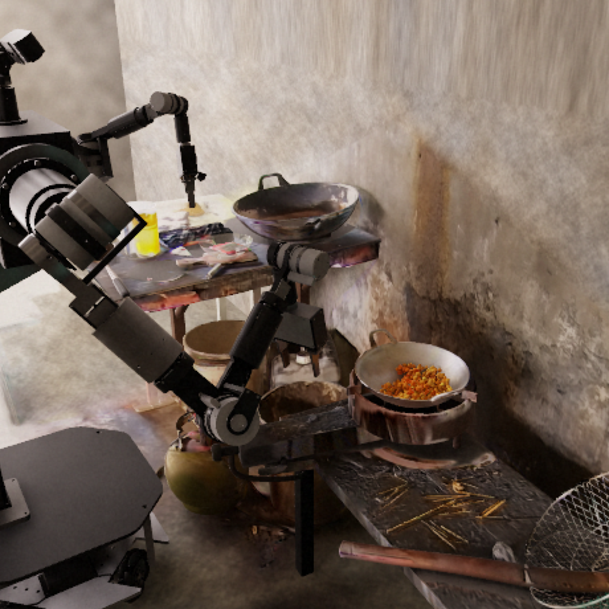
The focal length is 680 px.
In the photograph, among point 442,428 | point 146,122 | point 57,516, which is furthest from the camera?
point 146,122

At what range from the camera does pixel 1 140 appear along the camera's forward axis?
1267 millimetres

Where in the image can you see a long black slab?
(290, 440)

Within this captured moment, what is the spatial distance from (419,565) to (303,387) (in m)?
1.001

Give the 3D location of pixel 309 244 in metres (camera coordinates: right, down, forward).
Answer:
(0.015, -0.194, 2.194)

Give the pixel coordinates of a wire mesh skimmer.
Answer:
(548,575)

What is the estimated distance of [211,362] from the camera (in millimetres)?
2366

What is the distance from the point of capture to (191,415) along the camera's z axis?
2171 millimetres

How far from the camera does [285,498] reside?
2079 mm

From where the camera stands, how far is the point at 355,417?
159.2cm

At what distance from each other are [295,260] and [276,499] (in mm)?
1082

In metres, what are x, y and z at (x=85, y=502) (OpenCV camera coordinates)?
(-0.548, 0.495, 1.712)

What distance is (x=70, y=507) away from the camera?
1.695 metres

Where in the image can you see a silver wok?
(372, 366)

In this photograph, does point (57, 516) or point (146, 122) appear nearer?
point (57, 516)

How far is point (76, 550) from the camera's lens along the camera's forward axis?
1.563 m

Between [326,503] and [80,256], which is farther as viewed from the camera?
[326,503]

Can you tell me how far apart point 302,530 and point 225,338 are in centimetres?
98.2

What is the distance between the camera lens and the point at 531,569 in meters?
1.220

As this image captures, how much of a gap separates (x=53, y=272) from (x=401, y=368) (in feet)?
3.039

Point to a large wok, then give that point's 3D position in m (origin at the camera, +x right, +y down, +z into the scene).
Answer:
(311, 223), at (0.023, -0.251, 2.097)
